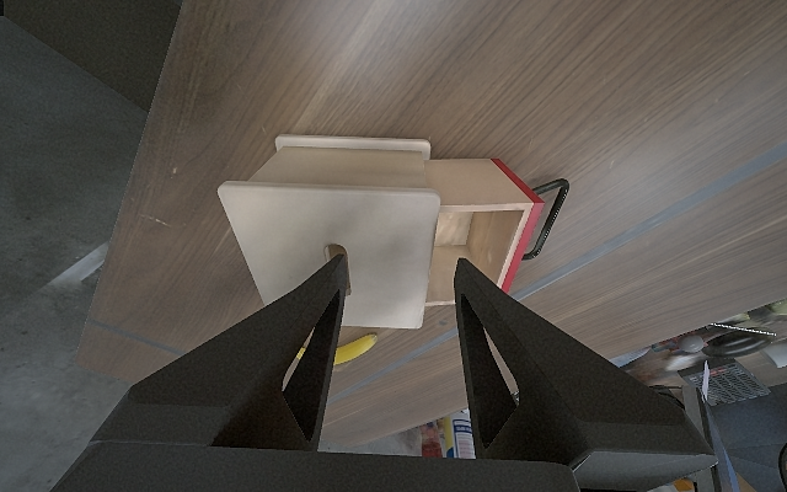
How far does the arm still need to advance before the fingertips are even with the banana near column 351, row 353? -> 0.164 metres
Q: lateral offset of the banana from the end effector's fingertips. -> 0.082 metres left
What's the forward offset of point column 576, row 165 from the fingertips along the tool axis? -> 0.187 metres
Which side would I find point column 695, row 20 on relative to my fingers, left or right? -> Right
Robot, how far forward along the approach axis is point column 695, row 20 from your fingertips? -> 0.186 metres
The gripper must shift which way to line up with point column 576, row 165, left or right? -> Right
